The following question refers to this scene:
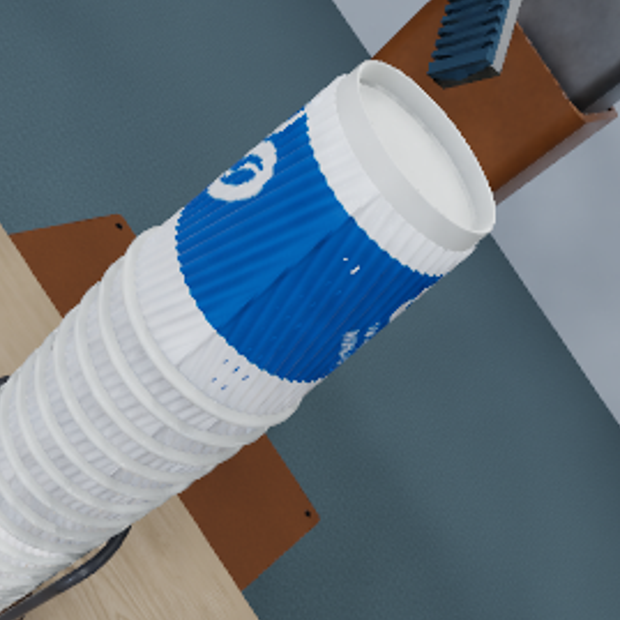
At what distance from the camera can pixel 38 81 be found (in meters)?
1.747

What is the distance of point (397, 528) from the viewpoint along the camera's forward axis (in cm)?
179.6

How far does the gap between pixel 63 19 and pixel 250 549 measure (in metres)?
1.402

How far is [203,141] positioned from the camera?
6.896 ft

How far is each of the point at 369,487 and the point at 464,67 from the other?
159.0 cm

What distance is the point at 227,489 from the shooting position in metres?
1.095

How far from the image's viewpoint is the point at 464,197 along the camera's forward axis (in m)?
0.255

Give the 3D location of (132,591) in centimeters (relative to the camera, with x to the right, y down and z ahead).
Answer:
(-11.2, 17.7, 48.4)

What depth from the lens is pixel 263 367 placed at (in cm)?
24.3

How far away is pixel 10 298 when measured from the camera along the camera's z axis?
1.803ft

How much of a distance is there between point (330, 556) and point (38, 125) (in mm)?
1043

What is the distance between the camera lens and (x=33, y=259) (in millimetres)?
1074

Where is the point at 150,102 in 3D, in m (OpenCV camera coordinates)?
(-0.386, -0.482, 2.022)

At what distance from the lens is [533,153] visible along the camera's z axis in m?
0.631

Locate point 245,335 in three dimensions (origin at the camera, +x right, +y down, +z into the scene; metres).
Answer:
(-0.019, 0.008, 0.237)
